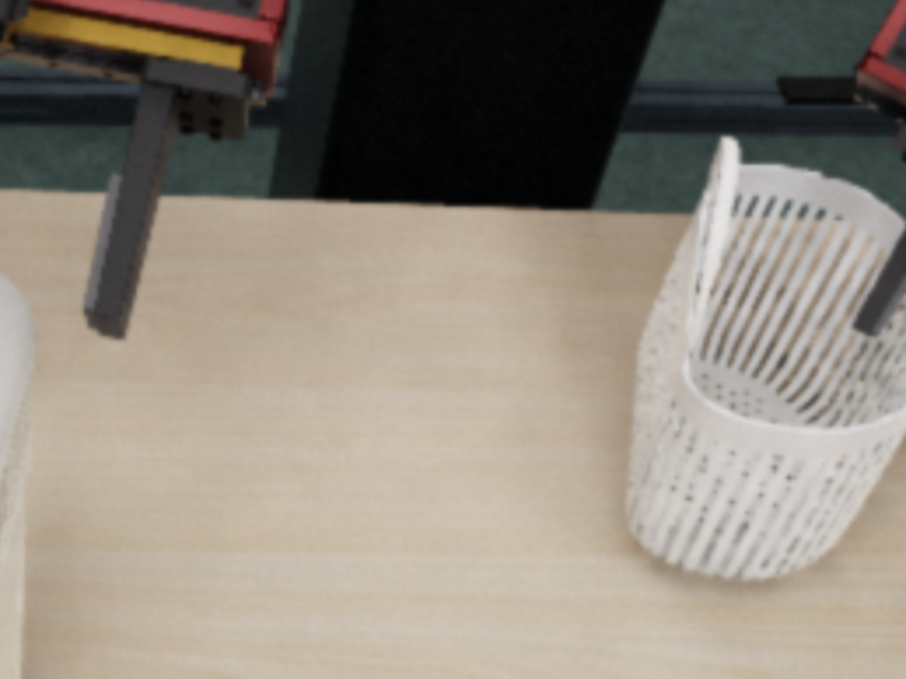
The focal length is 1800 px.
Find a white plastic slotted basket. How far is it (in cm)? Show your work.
Position in the image: (666, 365)
Edge pixels: (703, 573), (857, 189)
Size in pixels = √((857 - 703)² + (573 - 189)²) = 414 px
True size ≈ 16.0 cm
Distance from the camera = focal length × true size / size in pixels = 1800 × 16.0 / 414 = 69.6 cm
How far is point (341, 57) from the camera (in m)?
0.962
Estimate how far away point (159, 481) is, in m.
0.664
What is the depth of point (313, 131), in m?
1.041
